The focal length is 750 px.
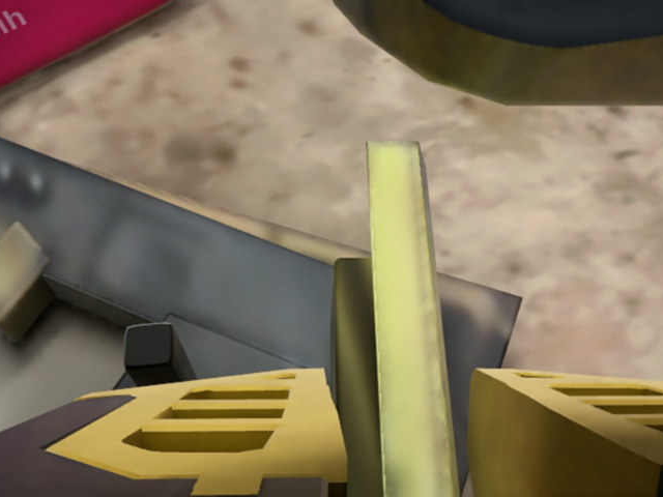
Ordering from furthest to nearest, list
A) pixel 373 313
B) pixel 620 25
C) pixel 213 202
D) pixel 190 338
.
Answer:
pixel 213 202, pixel 190 338, pixel 373 313, pixel 620 25

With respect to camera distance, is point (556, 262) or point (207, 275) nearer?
point (207, 275)

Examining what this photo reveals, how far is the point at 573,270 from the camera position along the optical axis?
174mm

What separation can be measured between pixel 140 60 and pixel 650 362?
171 mm

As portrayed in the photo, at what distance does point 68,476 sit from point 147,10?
0.731 feet

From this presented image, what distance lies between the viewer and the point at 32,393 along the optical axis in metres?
0.15

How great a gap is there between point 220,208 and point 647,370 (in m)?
0.10

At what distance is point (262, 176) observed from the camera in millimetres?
203

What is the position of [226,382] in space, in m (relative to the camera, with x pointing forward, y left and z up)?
(0.085, 0.012, -0.015)

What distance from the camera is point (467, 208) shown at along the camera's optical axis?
187 millimetres

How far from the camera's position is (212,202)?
0.657ft

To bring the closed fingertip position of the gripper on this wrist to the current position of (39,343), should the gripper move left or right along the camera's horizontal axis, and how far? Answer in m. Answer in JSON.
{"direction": "left", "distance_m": 0.071}

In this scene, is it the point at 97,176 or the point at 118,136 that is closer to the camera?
the point at 97,176

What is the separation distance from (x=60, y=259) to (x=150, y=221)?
0.02 metres

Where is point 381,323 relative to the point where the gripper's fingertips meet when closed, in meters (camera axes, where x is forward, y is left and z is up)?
(0.002, 0.002, 0.011)

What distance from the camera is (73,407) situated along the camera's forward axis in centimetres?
6.8

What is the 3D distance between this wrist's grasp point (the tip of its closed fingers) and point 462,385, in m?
0.04

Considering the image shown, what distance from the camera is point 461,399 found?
143mm

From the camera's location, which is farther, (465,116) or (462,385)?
(465,116)

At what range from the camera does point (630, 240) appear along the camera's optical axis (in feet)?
0.58

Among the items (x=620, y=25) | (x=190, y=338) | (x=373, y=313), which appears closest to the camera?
(x=620, y=25)

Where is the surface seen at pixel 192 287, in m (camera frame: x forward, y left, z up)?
(0.146, 0.027, -0.008)

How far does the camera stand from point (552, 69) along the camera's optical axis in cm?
1.8

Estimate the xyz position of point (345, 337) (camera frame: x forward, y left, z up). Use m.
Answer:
(0.110, -0.002, -0.013)

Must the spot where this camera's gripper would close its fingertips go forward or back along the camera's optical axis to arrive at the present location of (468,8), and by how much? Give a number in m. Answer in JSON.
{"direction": "back", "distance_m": 0.085}

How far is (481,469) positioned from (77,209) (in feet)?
0.33

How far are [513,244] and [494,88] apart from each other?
0.16 m
